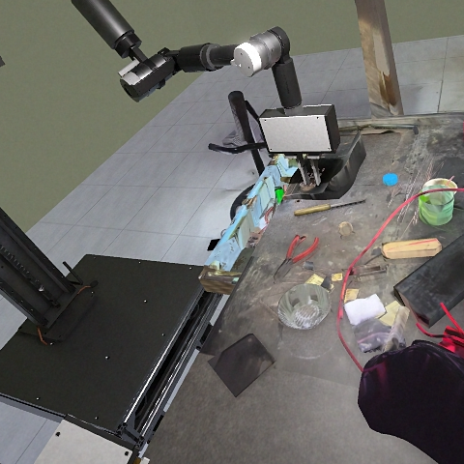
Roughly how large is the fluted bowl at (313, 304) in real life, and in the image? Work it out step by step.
Real size ~ 8.9 cm
Edge pixels: (277, 305), (331, 305)
Size in the image = 331 - 277 = 54 px
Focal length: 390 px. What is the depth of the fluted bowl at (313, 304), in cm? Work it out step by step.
Depth = focal length * real size / size in the image = 390 * 8.9 / 54 = 64.3 cm
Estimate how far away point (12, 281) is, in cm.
105.7
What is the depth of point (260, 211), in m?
1.001
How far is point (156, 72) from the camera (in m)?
0.858
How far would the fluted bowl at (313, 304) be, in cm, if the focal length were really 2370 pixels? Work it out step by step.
Depth = focal length * real size / size in the image = 2370 * 8.9 / 54 = 390.6 cm
